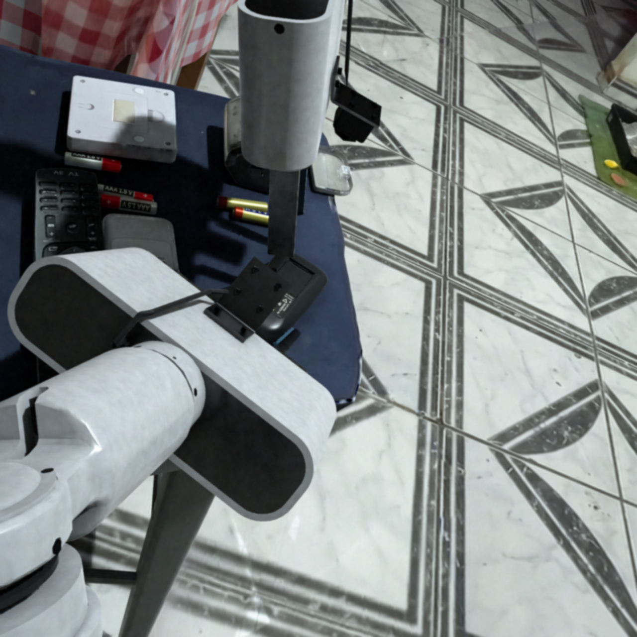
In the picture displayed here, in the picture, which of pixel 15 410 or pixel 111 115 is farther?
pixel 111 115

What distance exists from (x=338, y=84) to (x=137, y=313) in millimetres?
212

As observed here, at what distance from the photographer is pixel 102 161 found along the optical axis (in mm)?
552

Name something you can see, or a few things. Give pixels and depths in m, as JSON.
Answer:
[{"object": "clear plastic lid", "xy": [338, 175], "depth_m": 0.664}, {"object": "white square box", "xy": [99, 129], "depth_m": 0.554}]

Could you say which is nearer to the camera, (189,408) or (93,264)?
(189,408)

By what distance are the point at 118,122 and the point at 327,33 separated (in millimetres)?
272

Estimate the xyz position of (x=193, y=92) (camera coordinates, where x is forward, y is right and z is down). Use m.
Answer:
(0.667, -0.120, -0.218)

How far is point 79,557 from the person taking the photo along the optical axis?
0.665 ft

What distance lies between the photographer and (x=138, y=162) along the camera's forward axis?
1.904ft

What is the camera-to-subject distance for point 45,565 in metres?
0.189

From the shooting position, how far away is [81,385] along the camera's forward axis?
235 millimetres

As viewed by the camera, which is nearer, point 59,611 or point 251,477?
point 59,611

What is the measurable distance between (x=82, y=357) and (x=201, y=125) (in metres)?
0.374

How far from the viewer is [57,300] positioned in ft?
1.049

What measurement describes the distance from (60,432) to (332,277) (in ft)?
1.247

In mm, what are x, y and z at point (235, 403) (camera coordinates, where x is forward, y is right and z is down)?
(313, -38, 38)

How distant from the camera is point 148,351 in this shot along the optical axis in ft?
0.945

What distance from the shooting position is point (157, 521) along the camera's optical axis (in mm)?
625
